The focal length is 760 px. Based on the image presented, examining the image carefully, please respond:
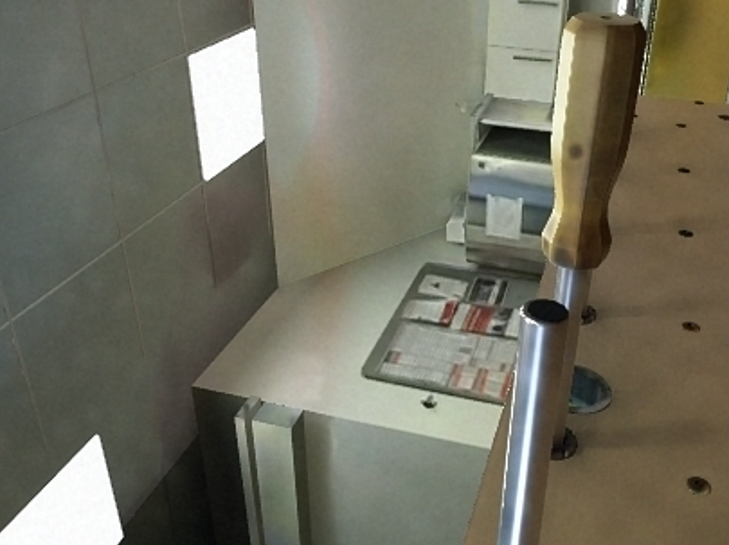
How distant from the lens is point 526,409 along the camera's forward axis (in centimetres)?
25.2

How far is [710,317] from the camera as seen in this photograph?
0.566 m

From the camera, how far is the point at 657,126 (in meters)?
0.959

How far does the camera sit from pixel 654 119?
0.985m

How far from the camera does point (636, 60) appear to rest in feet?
1.060

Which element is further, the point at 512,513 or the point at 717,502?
the point at 717,502

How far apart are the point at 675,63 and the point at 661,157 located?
0.704m

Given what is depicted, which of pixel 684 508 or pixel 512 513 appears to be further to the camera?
pixel 684 508

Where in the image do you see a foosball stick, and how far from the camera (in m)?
[594, 74], 0.324 m

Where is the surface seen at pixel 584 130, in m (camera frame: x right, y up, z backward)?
(0.103, 0.066, -0.338)

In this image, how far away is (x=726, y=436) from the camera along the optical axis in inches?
17.79

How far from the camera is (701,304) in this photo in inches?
22.90

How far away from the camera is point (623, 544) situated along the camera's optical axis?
0.386m

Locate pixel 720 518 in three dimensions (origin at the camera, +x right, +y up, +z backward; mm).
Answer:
(195, -133, -397)

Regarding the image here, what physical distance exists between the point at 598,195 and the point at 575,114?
0.143 ft

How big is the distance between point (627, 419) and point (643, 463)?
38 mm

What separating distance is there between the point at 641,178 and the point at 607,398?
401 millimetres
